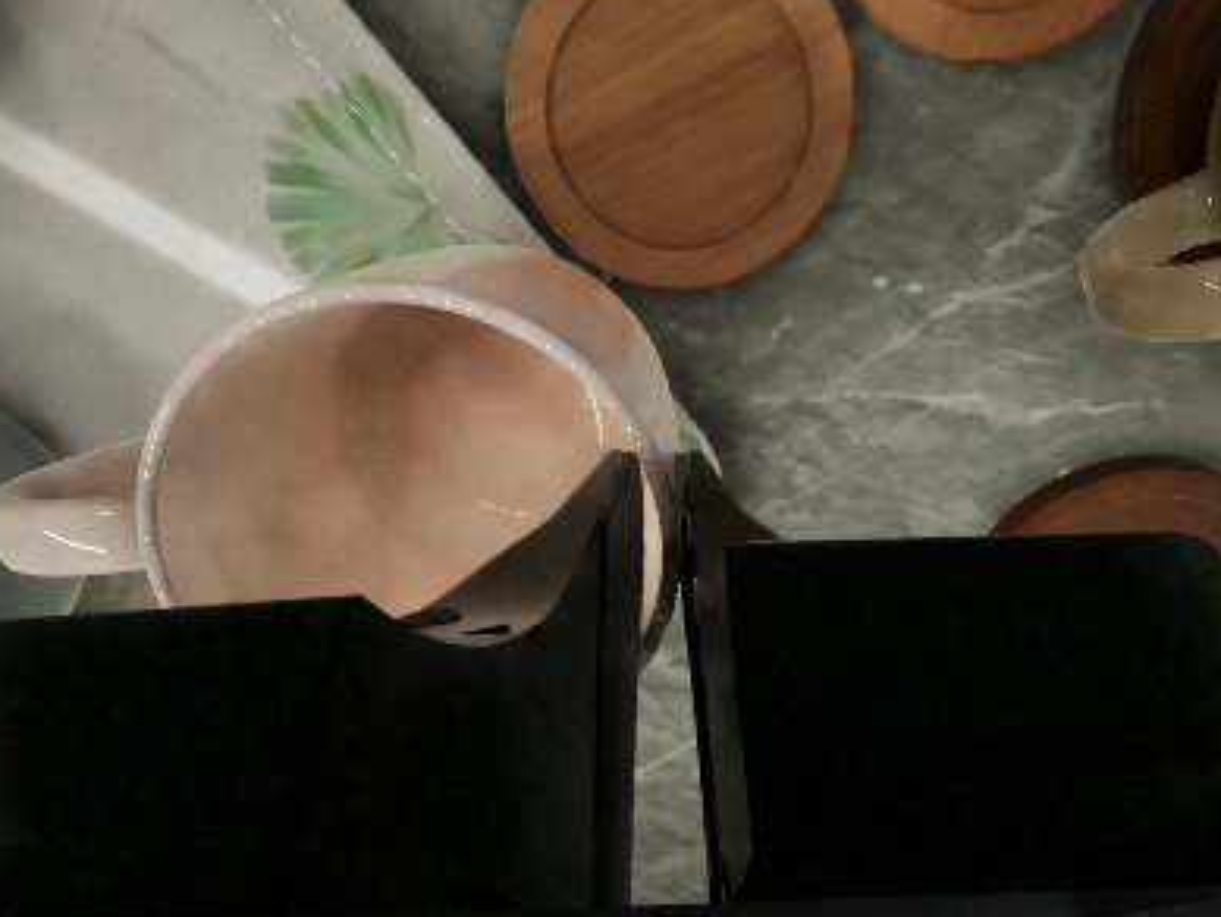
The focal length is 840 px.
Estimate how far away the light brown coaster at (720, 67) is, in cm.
21.6
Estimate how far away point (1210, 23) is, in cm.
20.8
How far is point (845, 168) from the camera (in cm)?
23.3
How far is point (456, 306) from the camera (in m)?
0.122
